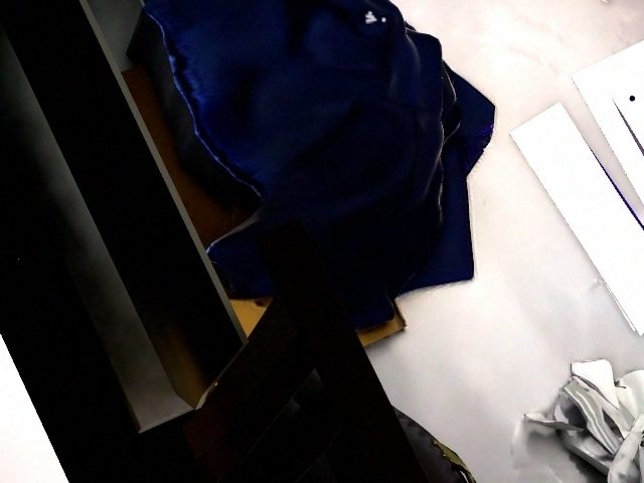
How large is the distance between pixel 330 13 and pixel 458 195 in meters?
0.355

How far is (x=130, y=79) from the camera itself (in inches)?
142.58

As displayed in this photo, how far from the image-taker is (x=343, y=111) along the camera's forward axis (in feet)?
11.506

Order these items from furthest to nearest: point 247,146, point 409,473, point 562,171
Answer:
point 562,171 → point 247,146 → point 409,473

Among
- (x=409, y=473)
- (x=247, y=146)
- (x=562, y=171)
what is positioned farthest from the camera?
(x=562, y=171)

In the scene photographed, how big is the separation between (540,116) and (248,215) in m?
0.494

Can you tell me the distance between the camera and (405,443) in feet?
8.438

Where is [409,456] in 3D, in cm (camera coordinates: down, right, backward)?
(21.7, 8.8, -256.9)

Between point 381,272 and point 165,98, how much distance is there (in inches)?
15.44

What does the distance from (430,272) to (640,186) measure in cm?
35.5

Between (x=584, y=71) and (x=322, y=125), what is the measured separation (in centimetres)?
50.1

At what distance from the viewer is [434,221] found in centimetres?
365.2

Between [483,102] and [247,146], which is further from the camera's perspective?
[483,102]

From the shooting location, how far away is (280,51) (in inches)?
138.28

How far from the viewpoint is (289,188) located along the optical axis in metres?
3.491

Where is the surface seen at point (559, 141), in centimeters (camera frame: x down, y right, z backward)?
(-14.8, 35.1, -375.1)

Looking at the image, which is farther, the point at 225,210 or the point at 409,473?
the point at 225,210

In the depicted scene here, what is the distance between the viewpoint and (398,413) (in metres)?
3.465

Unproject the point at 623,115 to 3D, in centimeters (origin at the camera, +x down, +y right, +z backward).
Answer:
(-18.8, 45.0, -379.0)

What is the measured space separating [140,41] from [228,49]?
15.8 centimetres

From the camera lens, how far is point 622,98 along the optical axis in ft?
12.459

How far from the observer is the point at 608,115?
149.00 inches

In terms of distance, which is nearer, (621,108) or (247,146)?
(247,146)
